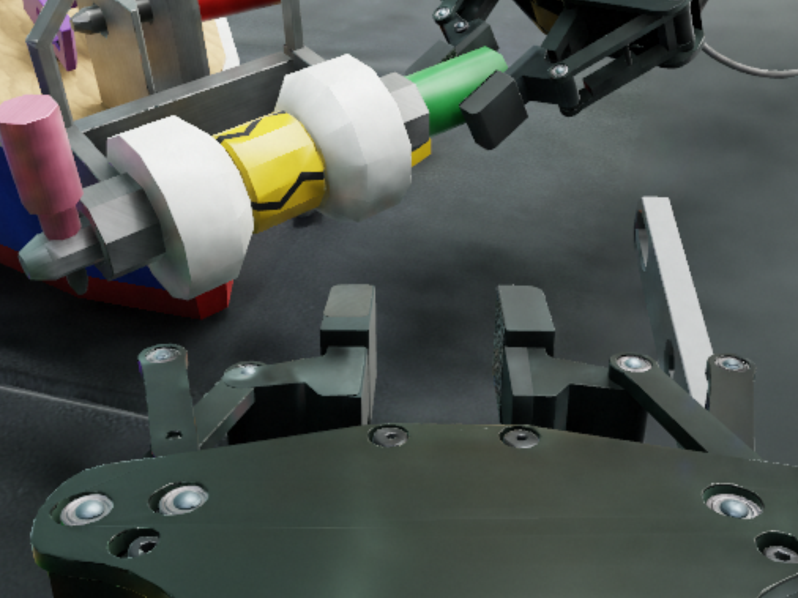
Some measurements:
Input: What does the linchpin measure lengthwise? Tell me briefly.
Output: around 3.7 cm
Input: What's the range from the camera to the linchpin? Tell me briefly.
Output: About 22.8 cm from the camera.
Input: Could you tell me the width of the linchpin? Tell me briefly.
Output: 1.5 cm or so.
